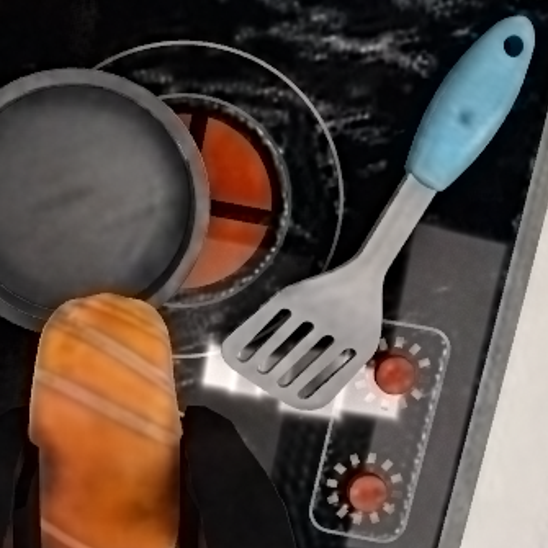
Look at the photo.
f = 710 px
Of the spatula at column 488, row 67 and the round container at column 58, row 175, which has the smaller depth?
round container

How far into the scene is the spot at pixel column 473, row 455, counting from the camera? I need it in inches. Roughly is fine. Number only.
9

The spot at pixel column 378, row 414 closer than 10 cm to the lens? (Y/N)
N

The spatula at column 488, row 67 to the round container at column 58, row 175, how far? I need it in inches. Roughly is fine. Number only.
5

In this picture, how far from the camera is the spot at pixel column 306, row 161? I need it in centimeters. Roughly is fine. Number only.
20

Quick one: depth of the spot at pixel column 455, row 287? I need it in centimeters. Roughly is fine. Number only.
22

